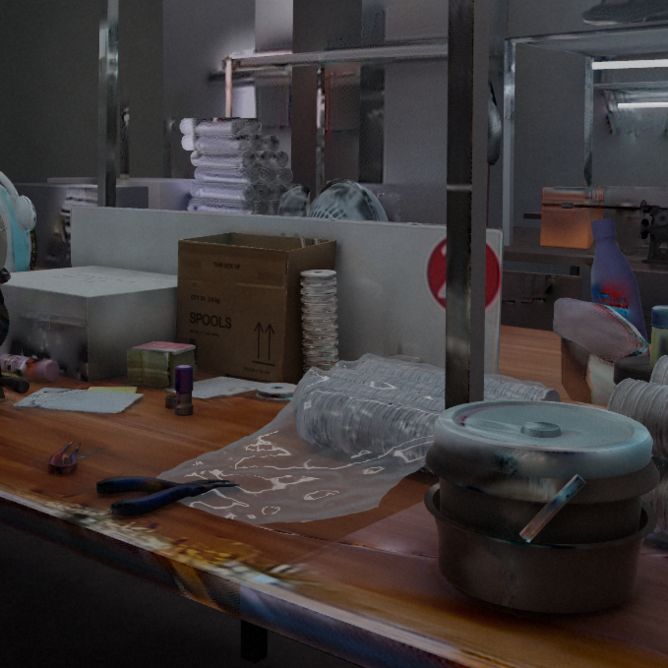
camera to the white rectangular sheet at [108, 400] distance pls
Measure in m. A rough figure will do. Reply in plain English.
The white rectangular sheet at [108, 400] sits 1.23 m from the camera.

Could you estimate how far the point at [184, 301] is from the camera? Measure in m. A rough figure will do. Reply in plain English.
The point at [184, 301] is at a depth of 1.43 m.

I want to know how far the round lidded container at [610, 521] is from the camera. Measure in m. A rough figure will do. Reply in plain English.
From the viewpoint of this photo, the round lidded container at [610, 521] is 0.69 m away.

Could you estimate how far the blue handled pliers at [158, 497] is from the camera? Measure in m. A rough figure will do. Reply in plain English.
The camera is separated from the blue handled pliers at [158, 497] by 0.87 m.

